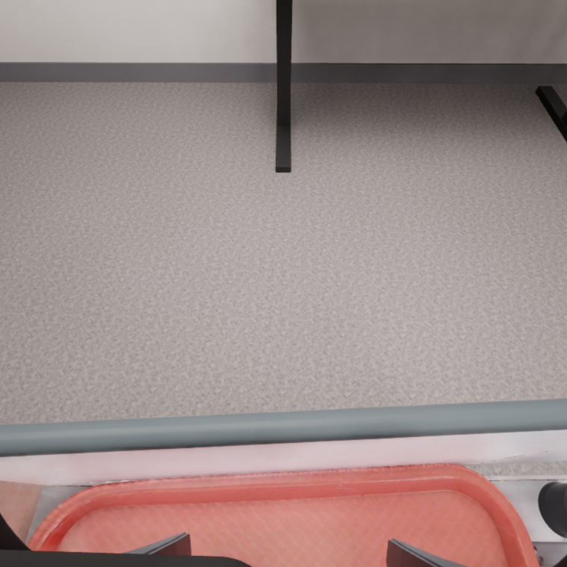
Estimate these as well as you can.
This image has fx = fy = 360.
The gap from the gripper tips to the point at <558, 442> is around 20.3 cm.
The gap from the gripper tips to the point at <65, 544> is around 27.6 cm.
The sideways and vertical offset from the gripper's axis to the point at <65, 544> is 18.8 cm to the left and 15.8 cm down.
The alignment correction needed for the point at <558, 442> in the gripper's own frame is 17.5 cm to the right and 2.8 cm down.
